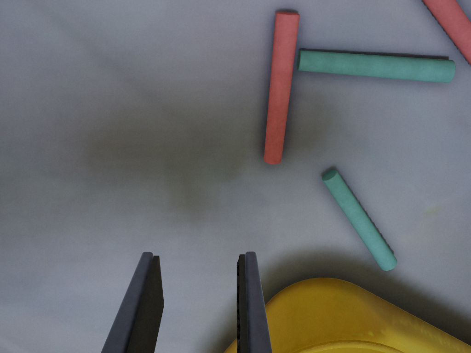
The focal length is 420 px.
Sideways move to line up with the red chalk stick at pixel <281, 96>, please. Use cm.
3.5 centimetres right.
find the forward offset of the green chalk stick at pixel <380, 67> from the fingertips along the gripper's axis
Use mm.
71 millimetres.
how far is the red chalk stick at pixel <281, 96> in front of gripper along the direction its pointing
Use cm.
7.0 centimetres.
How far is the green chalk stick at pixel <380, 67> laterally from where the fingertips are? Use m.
0.081 metres right.
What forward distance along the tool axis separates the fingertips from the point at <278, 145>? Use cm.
7.1 centimetres.
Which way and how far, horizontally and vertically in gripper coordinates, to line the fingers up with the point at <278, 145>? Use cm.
3.5 centimetres right, 2.6 centimetres up.
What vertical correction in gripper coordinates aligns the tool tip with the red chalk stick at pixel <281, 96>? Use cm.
5.2 centimetres up.
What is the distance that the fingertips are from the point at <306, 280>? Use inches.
4.5 inches.
